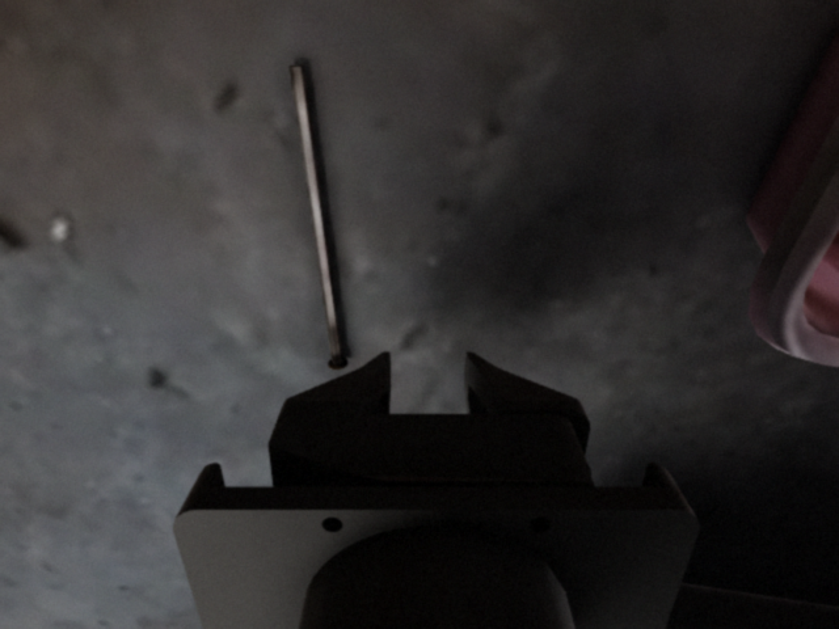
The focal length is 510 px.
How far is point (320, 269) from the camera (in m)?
0.202
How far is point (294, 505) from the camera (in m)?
0.098
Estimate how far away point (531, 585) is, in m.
0.094
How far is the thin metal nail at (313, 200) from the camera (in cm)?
19.6
